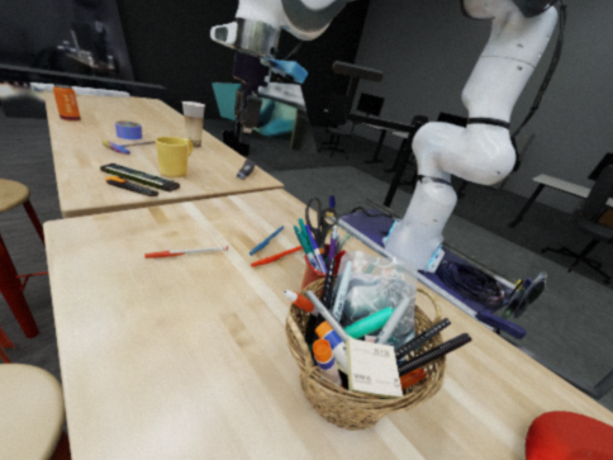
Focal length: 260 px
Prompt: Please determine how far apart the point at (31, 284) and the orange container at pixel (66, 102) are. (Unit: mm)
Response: 1158 mm

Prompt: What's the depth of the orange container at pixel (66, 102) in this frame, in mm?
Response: 992 mm

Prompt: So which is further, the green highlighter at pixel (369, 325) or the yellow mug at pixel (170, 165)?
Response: The yellow mug

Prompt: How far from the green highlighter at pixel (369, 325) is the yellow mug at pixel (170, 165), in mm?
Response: 726 mm

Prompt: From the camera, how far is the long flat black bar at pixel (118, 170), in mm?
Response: 712 mm

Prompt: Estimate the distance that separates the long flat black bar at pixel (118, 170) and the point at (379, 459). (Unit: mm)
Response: 848 mm

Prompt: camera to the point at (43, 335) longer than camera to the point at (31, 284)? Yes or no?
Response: No

